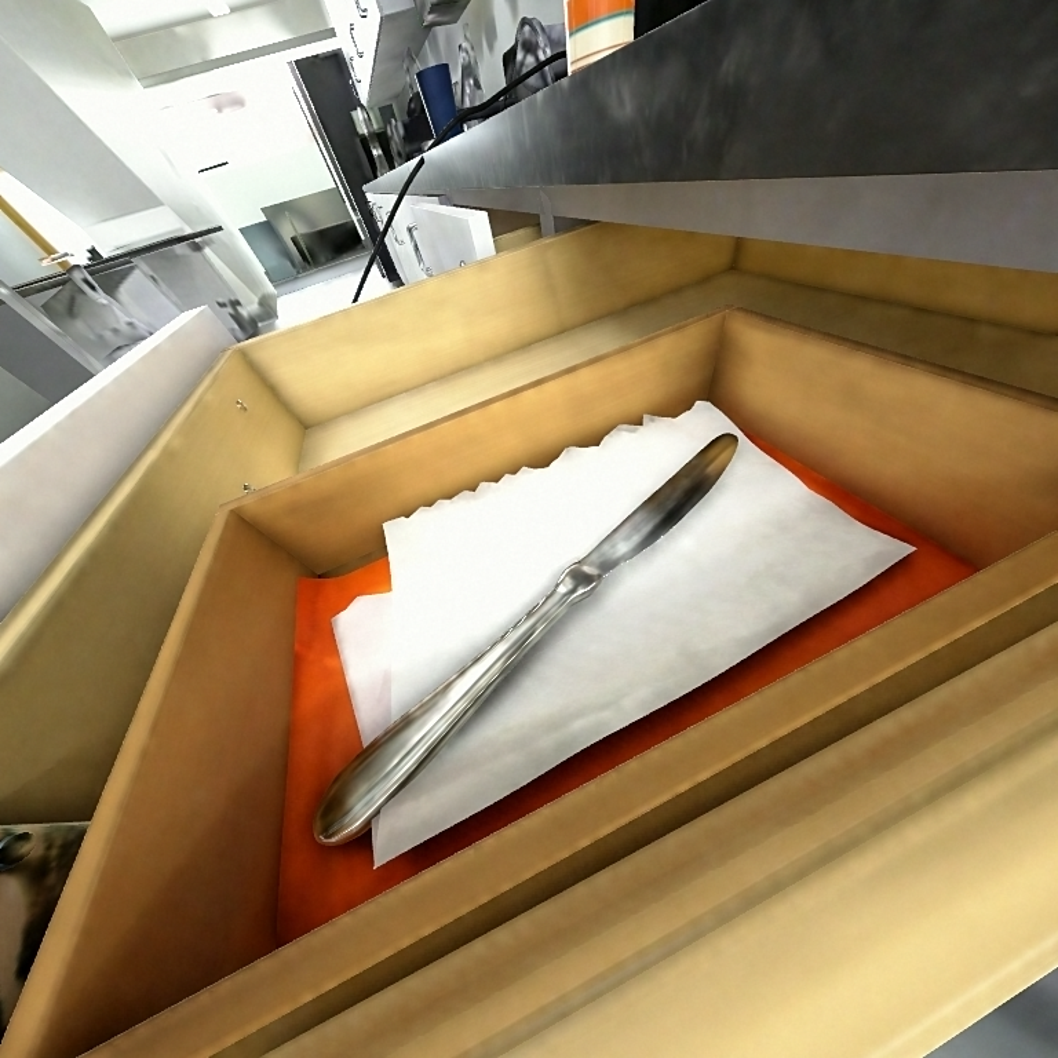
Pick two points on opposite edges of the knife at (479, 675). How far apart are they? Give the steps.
Real size ≈ 22.8 cm
Edge pixels: (315, 838), (725, 432)
Size in the image = sqrt((725 - 315)^2 + (838 - 432)^2) = 577 px
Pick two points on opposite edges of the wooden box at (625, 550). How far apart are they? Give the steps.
Real size ≈ 26.3 cm
Edge pixels: (75, 858), (953, 367)
Size in the image = sqrt((953 - 75)^2 + (858 - 367)^2) = 1006 px
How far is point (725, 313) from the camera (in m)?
0.161
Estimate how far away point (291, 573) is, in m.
0.156
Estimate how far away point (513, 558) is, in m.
0.153
